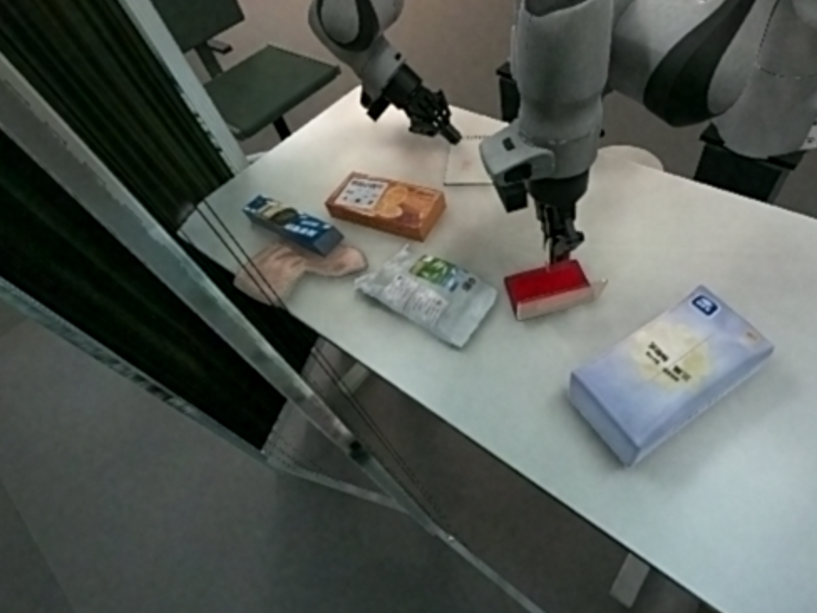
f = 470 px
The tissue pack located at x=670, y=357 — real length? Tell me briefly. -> 225 millimeters or so.
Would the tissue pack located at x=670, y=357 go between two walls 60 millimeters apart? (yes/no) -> no
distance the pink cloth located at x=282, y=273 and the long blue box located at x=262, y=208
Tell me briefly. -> Just about 173 millimeters.
